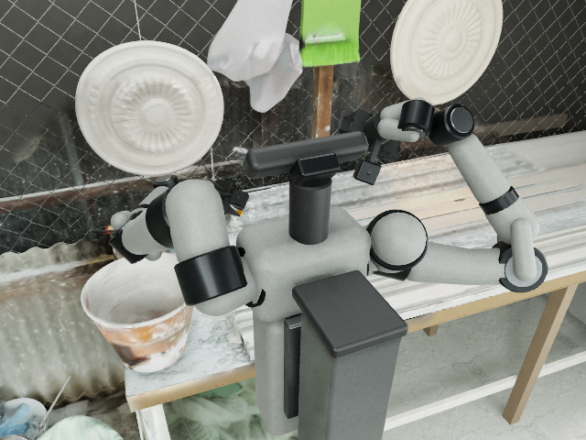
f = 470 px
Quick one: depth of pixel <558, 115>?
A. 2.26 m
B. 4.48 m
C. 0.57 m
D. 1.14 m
A
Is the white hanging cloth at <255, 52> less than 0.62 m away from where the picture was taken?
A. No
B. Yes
A
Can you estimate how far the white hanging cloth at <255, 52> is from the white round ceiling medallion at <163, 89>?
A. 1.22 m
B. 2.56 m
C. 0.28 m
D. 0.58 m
C
